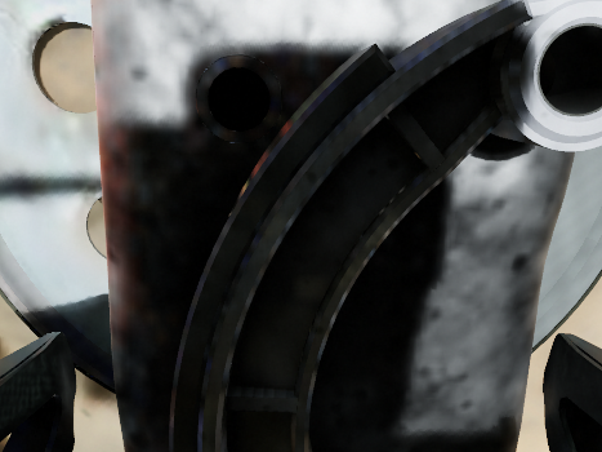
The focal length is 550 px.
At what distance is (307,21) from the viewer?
85 millimetres

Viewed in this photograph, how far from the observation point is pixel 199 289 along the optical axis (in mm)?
70

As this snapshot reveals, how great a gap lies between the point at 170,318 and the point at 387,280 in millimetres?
39

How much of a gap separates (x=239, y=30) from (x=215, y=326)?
4.5 centimetres

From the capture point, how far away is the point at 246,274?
6.9 centimetres

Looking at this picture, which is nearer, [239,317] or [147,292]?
[239,317]

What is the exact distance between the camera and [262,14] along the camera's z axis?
0.084m

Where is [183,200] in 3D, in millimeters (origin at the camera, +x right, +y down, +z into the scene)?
(-20, -4, 92)

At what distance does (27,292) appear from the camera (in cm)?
15.0

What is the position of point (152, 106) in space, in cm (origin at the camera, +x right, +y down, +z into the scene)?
(-2.4, -1.9, 8.7)

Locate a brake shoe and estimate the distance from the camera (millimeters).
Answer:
(348, 128), 65 millimeters

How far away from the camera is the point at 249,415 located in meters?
0.083

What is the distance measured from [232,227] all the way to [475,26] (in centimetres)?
3.7

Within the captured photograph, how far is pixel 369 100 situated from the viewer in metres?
0.065

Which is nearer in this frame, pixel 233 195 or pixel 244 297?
pixel 244 297

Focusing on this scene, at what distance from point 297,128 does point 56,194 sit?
0.335ft

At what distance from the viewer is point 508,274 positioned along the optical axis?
9.7 cm
